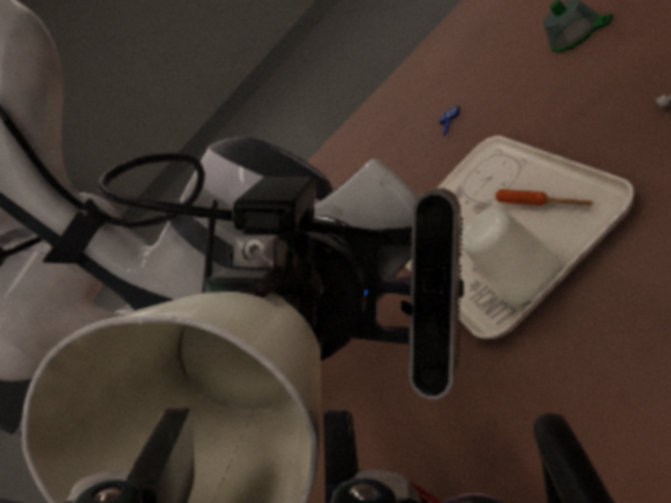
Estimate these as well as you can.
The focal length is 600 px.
quick check: the dome at column 570, row 22 or pixel column 416, row 227 closer to cam?
pixel column 416, row 227
In this image, which is closer: pixel column 381, row 254 or pixel column 33, row 278?
pixel column 381, row 254
How far is the dome at column 570, row 22 located from pixel column 356, row 167? Round it.
about 46 centimeters
Is pixel column 356, row 167 at less than 300 centimeters from the camera?
yep
Which one is closer to the lens, pixel column 329, row 172 or pixel column 434, row 379, in this image?
pixel column 434, row 379
How far does pixel column 41, row 283 lie from the point of view of this shot? Round it.
about 65 centimeters
Compute the norm of the vector from pixel column 381, row 254 to pixel column 33, row 278. Round it.
about 45 centimeters
